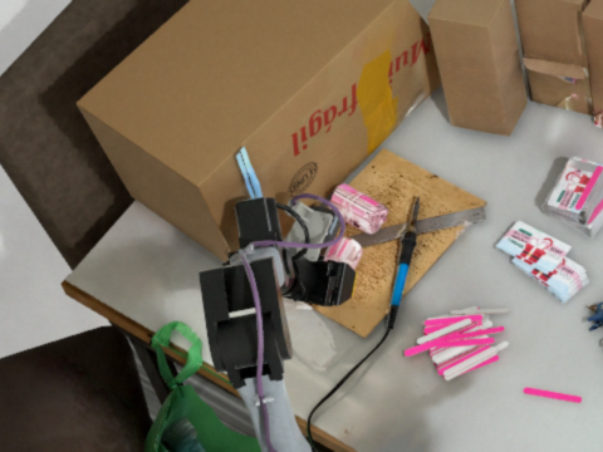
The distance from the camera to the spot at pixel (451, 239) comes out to 2.99 metres.
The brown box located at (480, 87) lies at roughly 3.01 metres from the camera.
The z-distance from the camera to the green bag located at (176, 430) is 3.12 metres.
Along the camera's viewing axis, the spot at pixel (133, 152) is 2.89 metres out.
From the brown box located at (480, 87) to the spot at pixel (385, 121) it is 0.16 metres.
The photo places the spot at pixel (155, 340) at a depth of 3.00 metres.
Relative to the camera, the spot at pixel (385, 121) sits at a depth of 3.08 metres.
